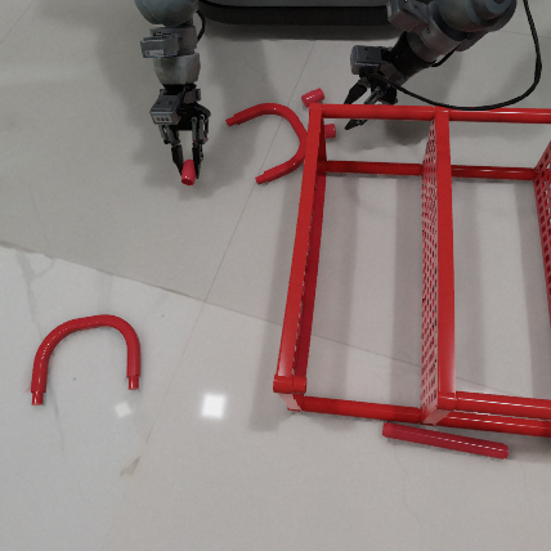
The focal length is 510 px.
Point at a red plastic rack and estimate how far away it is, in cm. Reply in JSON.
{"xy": [286, 381], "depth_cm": 61.4}
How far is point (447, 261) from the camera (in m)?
0.665
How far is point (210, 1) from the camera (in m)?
1.078
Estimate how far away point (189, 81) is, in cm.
81.2
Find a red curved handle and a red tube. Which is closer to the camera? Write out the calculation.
Red curved handle: at (122, 327), depth ≈ 83.7 cm
Red tube: at (417, 437), depth ≈ 71.7 cm
Comparison: 71.7 < 83.7
Closer: red tube
